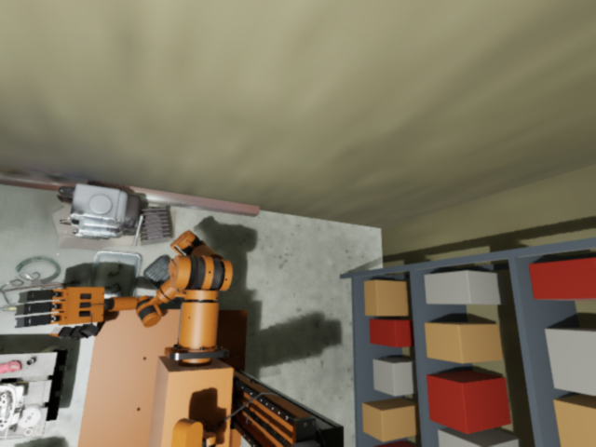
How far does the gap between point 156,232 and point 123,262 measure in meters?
0.228

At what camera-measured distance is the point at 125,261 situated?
1664mm

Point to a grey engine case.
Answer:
(111,214)

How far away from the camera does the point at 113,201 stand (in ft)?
4.807

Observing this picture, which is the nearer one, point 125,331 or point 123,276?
point 125,331

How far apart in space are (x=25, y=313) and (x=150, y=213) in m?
0.718

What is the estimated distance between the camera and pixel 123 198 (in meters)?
1.493

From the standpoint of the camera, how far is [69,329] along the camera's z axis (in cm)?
112.5

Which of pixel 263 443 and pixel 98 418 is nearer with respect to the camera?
pixel 263 443

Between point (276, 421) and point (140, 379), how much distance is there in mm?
742

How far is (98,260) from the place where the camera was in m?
1.604

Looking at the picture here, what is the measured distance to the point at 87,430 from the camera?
121.8 centimetres

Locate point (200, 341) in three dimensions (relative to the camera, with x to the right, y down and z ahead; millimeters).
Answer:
(-261, 316, 885)

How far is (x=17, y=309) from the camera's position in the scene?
103.0 centimetres

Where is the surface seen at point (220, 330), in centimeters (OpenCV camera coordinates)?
(-35.6, 48.8, 151.0)

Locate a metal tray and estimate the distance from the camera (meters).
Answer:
[105,263], 1.624 meters

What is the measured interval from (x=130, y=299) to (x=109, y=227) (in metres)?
0.394

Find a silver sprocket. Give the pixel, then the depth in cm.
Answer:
(31, 424), 113.2 cm

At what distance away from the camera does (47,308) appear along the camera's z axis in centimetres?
101.0

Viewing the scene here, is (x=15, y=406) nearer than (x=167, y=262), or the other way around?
(x=15, y=406)
